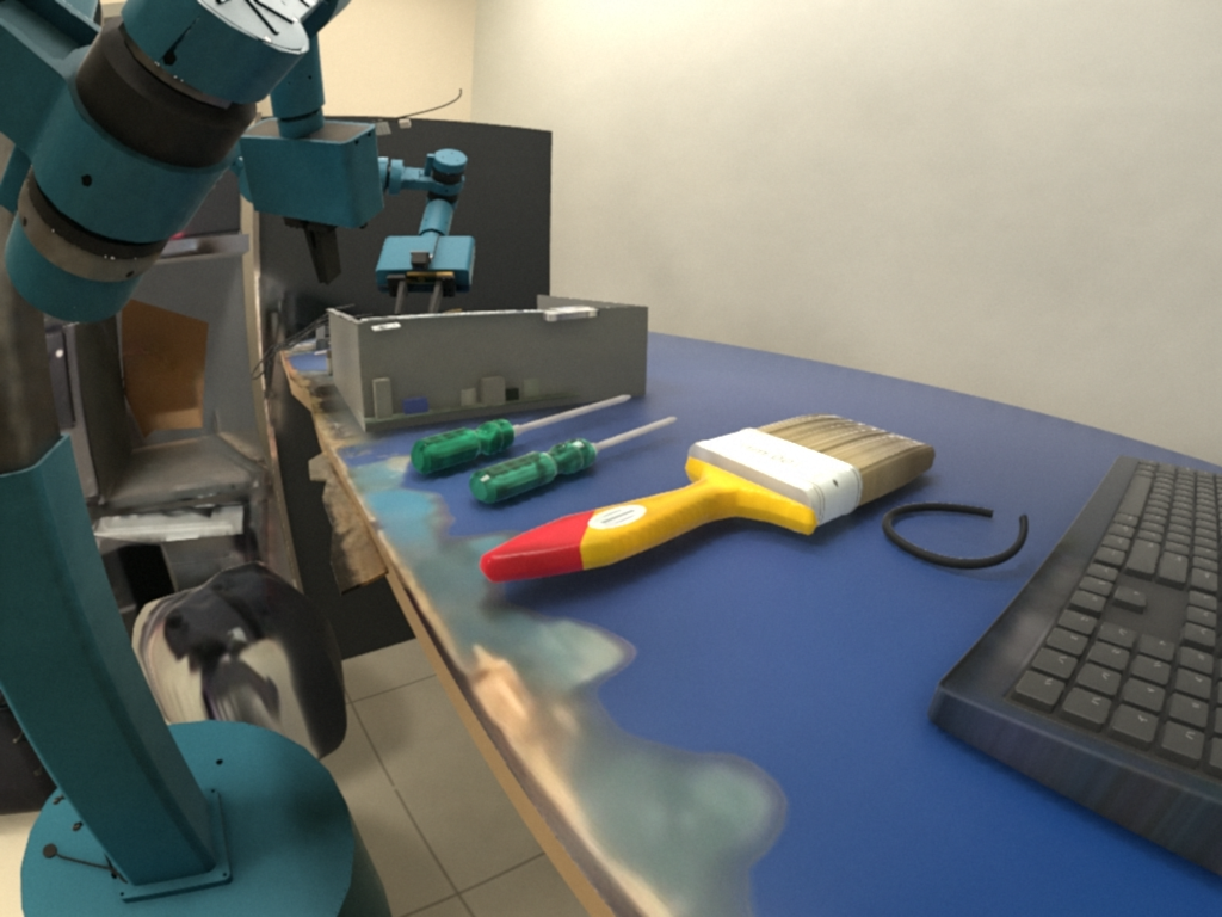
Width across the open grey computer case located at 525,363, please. 94mm.
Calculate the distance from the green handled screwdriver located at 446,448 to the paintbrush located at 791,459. 219mm.
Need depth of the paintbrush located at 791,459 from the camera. 332mm.
